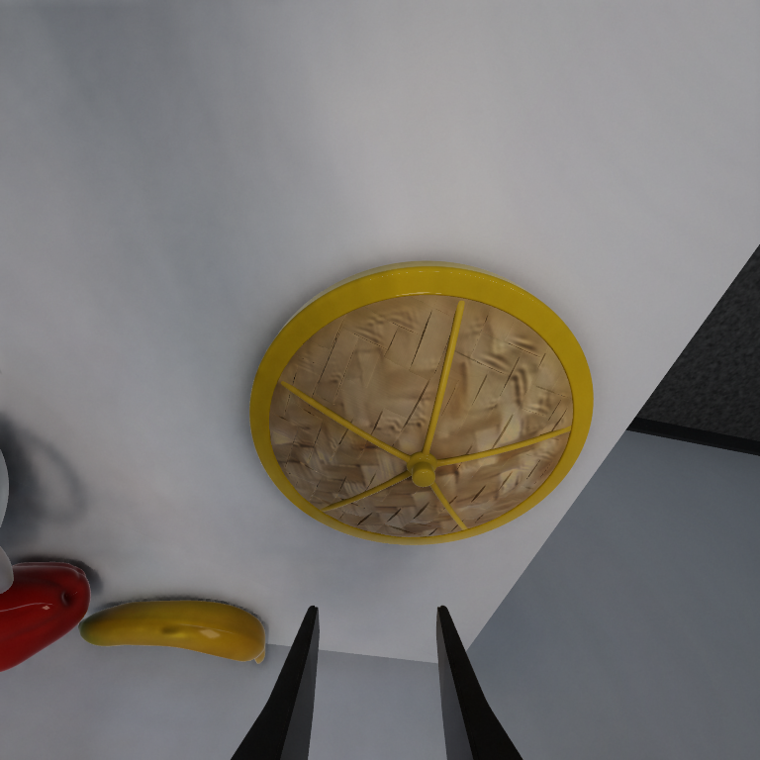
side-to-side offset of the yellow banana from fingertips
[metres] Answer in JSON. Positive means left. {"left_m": 0.189}
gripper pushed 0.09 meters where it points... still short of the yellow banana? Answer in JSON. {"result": true}
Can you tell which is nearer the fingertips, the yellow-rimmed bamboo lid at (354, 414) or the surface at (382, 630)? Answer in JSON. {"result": "yellow-rimmed bamboo lid"}
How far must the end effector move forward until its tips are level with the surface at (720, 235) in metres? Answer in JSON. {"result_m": 0.101}
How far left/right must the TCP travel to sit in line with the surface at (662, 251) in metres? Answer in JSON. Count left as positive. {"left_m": -0.152}
